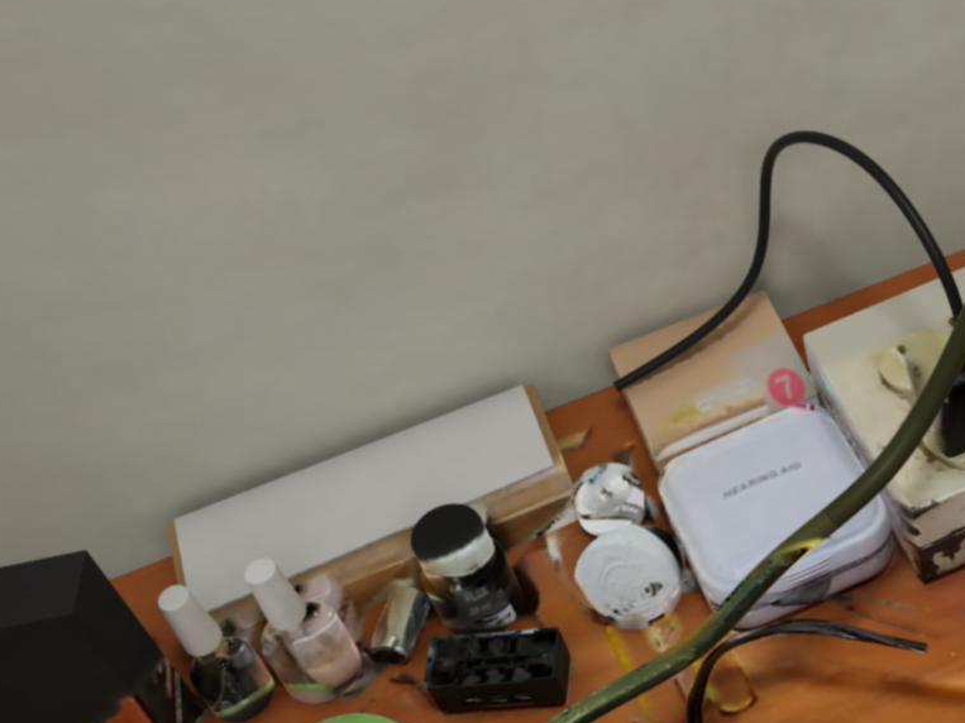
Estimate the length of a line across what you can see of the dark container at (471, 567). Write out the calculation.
Real span ≈ 3.2 cm
Edges: (426, 590), (504, 551)
Span in pixels = √((504 - 426)² + (590 - 551)²) = 87 px
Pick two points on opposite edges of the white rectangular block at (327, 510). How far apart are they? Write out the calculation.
Real span ≈ 14.8 cm
Edges: (183, 569), (539, 426)
Span in pixels = √((539 - 183)² + (569 - 426)²) = 384 px
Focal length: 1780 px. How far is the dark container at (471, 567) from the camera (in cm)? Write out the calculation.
Depth = focal length × real span / span in pixels = 1780 × 3.2 / 87 = 65.5 cm
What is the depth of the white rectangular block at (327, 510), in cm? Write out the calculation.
Depth = focal length × real span / span in pixels = 1780 × 14.8 / 384 = 68.6 cm
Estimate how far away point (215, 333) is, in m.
0.650
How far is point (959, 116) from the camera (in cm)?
68.4
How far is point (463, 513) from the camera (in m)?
0.637
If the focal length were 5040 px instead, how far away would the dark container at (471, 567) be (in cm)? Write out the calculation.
Depth = focal length × real span / span in pixels = 5040 × 3.2 / 87 = 185.4 cm
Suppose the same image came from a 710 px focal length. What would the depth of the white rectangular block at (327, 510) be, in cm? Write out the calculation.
Depth = focal length × real span / span in pixels = 710 × 14.8 / 384 = 27.4 cm
